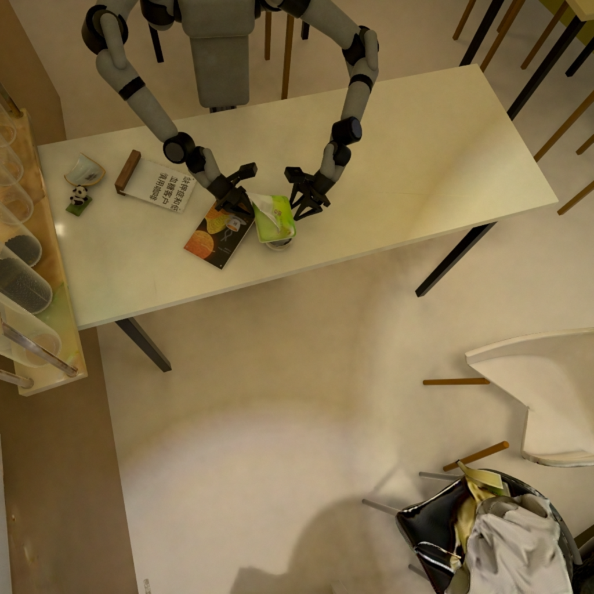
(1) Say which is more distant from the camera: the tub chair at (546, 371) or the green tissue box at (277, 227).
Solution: the tub chair
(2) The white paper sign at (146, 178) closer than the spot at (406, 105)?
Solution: yep
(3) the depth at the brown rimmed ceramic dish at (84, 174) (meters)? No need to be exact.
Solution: 1.3 meters
